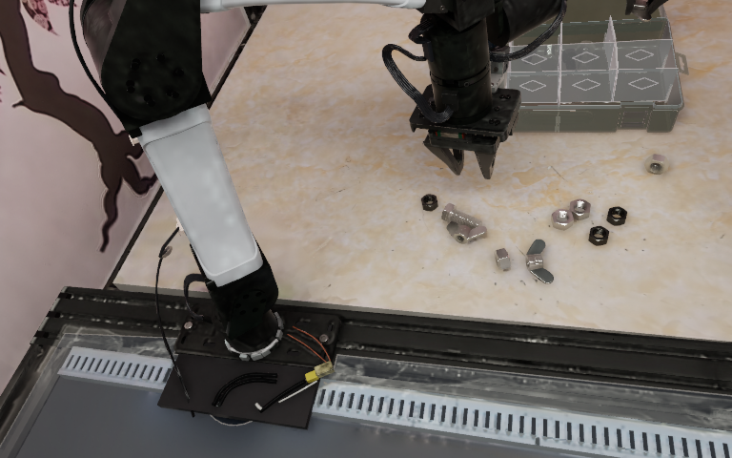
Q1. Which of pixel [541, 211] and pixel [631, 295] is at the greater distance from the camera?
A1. pixel [541, 211]

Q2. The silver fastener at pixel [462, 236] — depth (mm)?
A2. 668

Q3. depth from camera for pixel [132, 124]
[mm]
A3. 373

